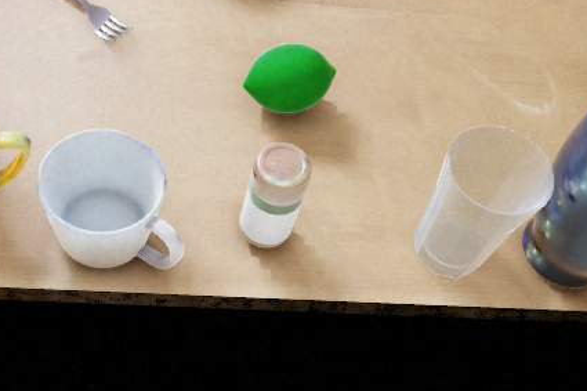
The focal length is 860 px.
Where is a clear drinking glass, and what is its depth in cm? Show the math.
Location: (462, 218)
Edges: (415, 255), (530, 141)
Span in the image = √((530 − 415)² + (255 − 141)²) = 162 px
Physical span ≈ 14.6 cm
Depth = focal length × physical span / span in the image = 860 × 14.6 / 162 = 77.5 cm
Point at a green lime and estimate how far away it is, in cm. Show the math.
Location: (289, 68)
Edges: (261, 106), (317, 50)
Span in the image = √((317 − 261)² + (106 − 50)²) = 79 px
Physical span ≈ 7.6 cm
Depth = focal length × physical span / span in the image = 860 × 7.6 / 79 = 82.7 cm
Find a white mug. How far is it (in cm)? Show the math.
Location: (100, 188)
Edges: (88, 130), (121, 263)
Span in the image = √((121 − 88)² + (263 − 130)²) = 137 px
Physical span ≈ 11.9 cm
Depth = focal length × physical span / span in the image = 860 × 11.9 / 137 = 74.7 cm
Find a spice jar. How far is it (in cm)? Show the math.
Location: (275, 191)
Edges: (248, 186), (300, 203)
Span in the image = √((300 − 248)² + (203 − 186)²) = 55 px
Physical span ≈ 4.6 cm
Depth = focal length × physical span / span in the image = 860 × 4.6 / 55 = 71.9 cm
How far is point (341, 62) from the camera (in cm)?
91.9
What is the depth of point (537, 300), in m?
0.798
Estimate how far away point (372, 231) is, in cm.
81.6
